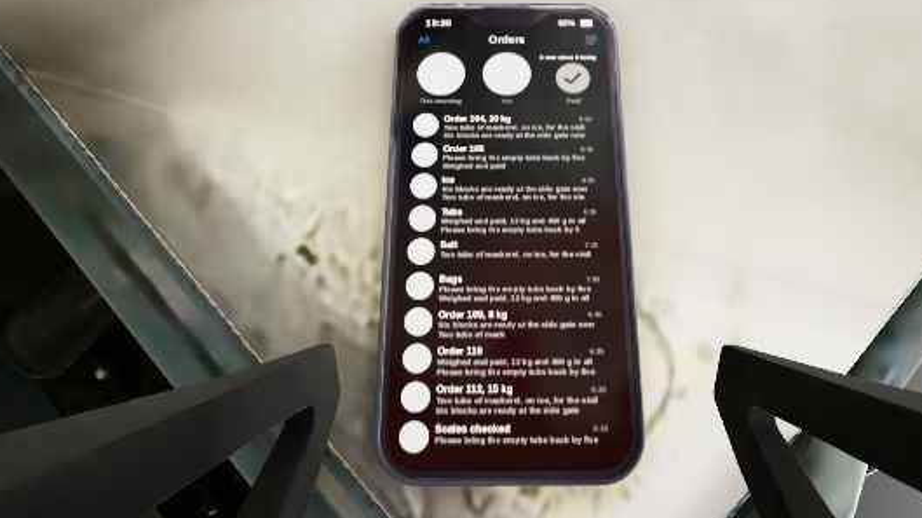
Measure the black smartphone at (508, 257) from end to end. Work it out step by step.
Actual span ≈ 14.8 cm
Edges: (508, 3), (508, 486)
Span in the image = 486 − 3 = 483 px
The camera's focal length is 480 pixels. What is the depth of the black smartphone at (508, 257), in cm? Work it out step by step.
Depth = focal length × actual span / span in the image = 480 × 14.8 / 483 = 14.7 cm
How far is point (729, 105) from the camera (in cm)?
16.5
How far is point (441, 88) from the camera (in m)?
0.154
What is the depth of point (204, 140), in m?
0.162
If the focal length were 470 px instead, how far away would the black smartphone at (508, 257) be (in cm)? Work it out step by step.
Depth = focal length × actual span / span in the image = 470 × 14.8 / 483 = 14.4 cm
